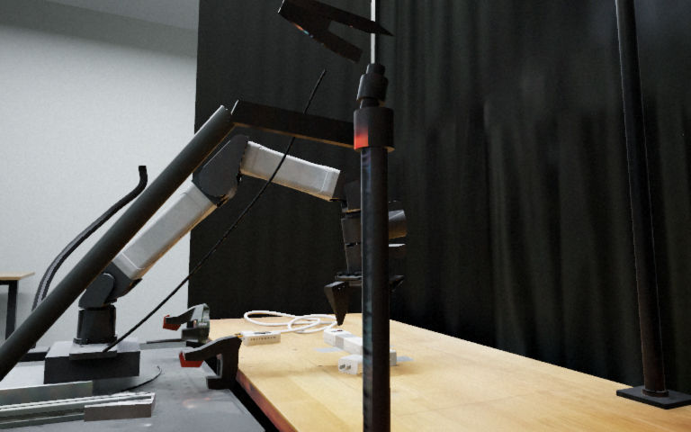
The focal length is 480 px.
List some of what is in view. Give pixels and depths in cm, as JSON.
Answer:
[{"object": "white power cord", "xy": [289, 330], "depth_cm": 124.8}, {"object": "white rounded bar", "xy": [255, 339], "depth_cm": 111.7}]

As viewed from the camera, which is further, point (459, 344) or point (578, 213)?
point (459, 344)

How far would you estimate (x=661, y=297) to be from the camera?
817mm

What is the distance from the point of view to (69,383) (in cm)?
77.7

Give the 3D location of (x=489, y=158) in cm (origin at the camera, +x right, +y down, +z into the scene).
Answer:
(35.7, -14.1, 119.4)

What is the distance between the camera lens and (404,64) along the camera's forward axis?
5.317 feet

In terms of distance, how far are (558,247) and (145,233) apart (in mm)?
817

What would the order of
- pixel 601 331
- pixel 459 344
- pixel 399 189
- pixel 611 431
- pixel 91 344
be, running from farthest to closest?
pixel 399 189, pixel 459 344, pixel 601 331, pixel 91 344, pixel 611 431

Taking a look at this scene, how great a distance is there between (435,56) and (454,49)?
9.7 cm

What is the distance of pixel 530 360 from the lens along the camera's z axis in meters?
1.014

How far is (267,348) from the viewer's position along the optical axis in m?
1.087

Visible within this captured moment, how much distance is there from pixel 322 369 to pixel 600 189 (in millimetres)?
640

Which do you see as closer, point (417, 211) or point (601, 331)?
point (601, 331)

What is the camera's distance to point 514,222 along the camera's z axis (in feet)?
3.694

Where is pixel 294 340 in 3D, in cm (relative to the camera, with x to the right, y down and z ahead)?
(-12.5, 30.7, 118.8)

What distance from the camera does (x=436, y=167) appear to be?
1.423 meters

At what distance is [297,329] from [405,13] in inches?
43.10

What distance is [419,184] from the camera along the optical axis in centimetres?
151.6
